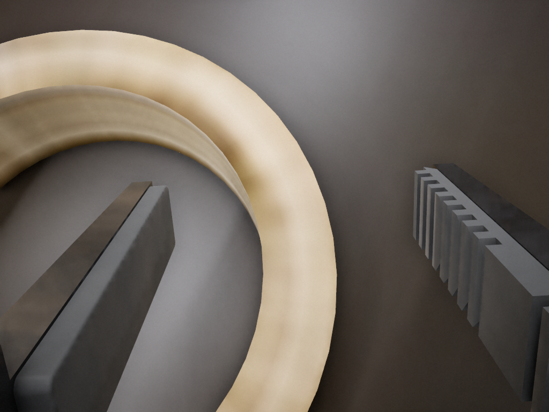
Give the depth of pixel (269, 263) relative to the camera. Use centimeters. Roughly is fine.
10
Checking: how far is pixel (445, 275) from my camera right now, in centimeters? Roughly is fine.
8
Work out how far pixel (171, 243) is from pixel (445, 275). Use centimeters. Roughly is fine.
5
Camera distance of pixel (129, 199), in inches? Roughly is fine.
3
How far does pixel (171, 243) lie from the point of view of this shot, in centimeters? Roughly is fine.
9
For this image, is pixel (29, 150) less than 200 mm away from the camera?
Yes
